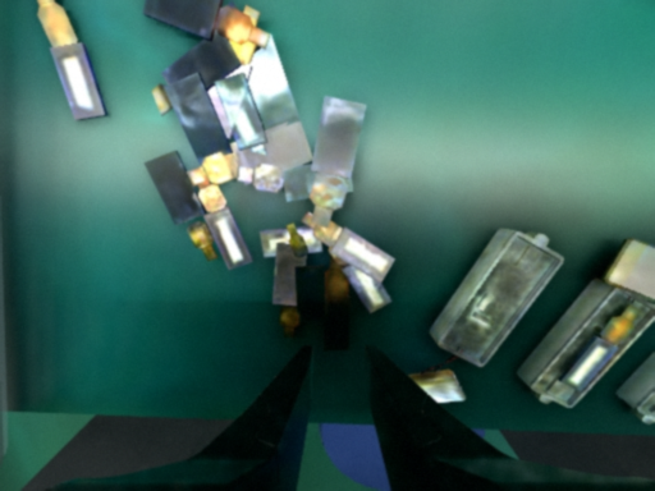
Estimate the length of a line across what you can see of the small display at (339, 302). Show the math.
Real size ≈ 1.2 cm
Edges: (325, 302), (350, 303)
Apparent size = √((350 − 325)² + (303 − 302)²) = 25 px
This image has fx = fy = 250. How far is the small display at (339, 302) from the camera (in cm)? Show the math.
Distance from the camera = focal length × real size / apparent size = 250 × 1.2 / 25 = 12.0 cm
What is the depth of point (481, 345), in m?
0.115
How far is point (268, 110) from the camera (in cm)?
9.8
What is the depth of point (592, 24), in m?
0.093
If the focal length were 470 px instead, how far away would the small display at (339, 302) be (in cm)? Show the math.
Distance from the camera = focal length × real size / apparent size = 470 × 1.2 / 25 = 22.6 cm
